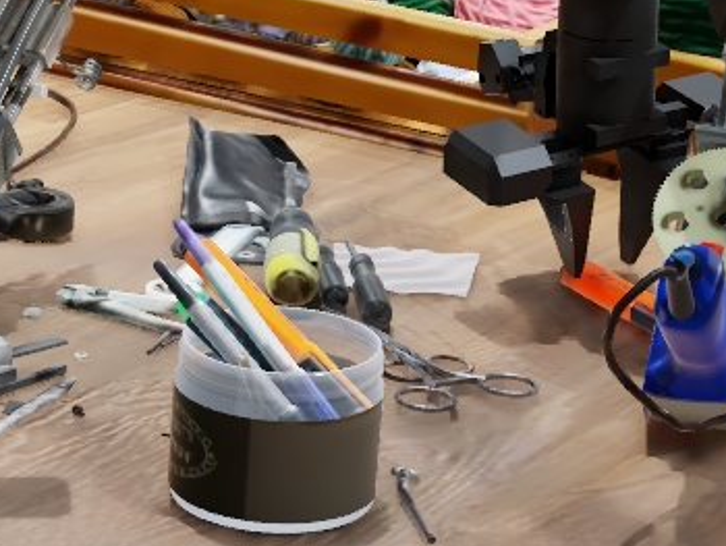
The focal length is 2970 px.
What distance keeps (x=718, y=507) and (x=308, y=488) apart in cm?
21.6

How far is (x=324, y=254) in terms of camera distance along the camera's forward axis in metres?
1.758

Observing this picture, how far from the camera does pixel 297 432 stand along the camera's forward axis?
1.375 m

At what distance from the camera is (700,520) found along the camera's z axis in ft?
4.745

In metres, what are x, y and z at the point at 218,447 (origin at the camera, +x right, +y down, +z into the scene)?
(-0.067, 0.081, 1.384)

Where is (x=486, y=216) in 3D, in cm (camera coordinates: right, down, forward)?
(7.9, -3.6, 189.7)

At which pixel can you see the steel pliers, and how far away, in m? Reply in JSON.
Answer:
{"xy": [117, 306], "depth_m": 1.658}

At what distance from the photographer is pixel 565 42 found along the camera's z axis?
5.491 ft

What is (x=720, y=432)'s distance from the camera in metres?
1.561

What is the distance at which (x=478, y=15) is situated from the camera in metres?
2.069

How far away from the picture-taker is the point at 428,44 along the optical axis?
78.71 inches

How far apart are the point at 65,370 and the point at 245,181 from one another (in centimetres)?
32.5

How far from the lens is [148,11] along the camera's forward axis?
210.9cm

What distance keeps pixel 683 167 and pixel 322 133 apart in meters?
0.521
